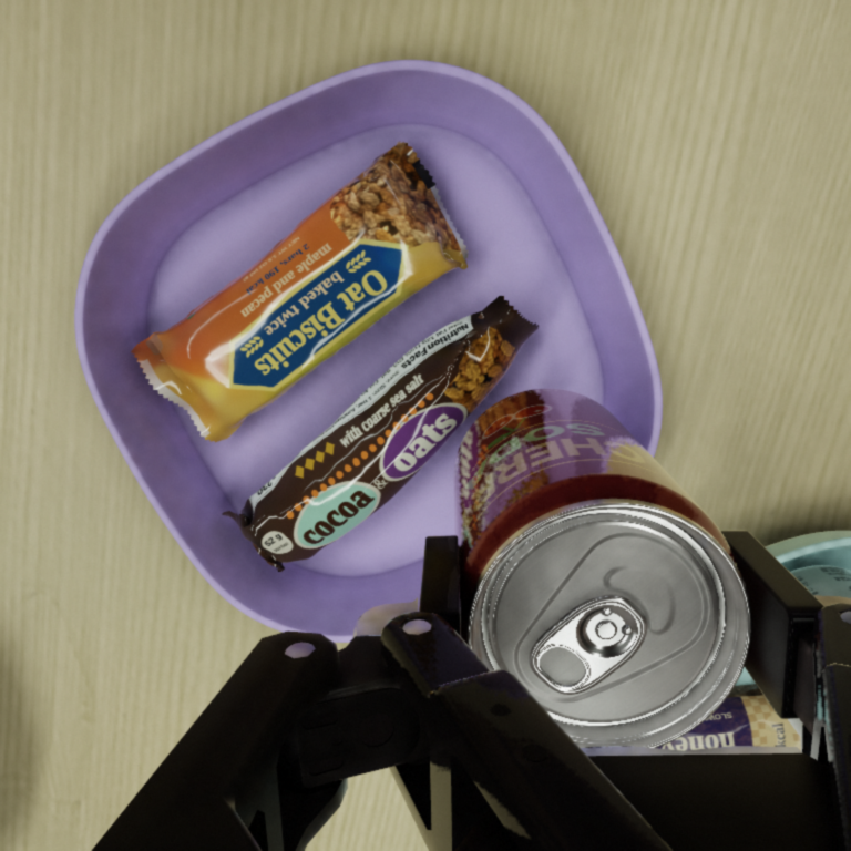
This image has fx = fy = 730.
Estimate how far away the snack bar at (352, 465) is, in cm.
25.9
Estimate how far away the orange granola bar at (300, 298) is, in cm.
25.9
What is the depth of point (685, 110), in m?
0.257
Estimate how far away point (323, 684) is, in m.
0.108
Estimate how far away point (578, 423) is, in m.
0.180
